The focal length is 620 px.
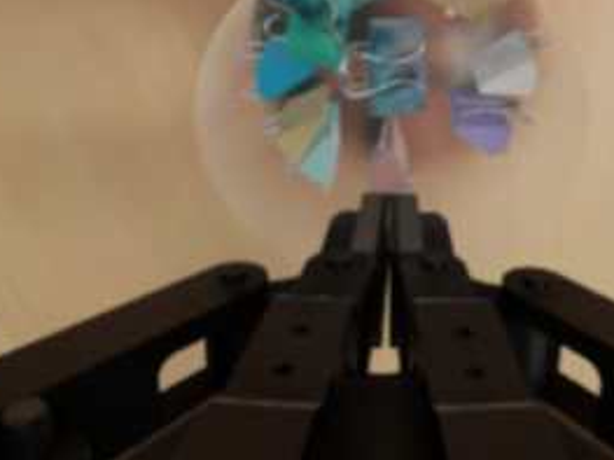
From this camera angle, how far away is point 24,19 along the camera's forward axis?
0.211 m

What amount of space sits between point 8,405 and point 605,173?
7.80 inches

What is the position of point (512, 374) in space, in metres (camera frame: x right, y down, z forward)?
(0.026, 0.018, 0.076)

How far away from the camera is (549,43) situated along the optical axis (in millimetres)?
168

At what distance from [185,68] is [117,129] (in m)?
0.036

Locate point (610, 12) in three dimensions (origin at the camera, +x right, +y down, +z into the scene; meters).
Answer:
(0.096, -0.069, 0.179)

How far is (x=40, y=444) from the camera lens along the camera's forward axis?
0.086m

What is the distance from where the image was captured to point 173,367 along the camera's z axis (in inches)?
12.04

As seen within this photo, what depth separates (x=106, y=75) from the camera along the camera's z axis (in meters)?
0.219

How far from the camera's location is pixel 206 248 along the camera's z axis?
0.260 metres

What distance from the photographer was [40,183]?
0.820 feet

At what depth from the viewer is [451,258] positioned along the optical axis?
0.117 metres
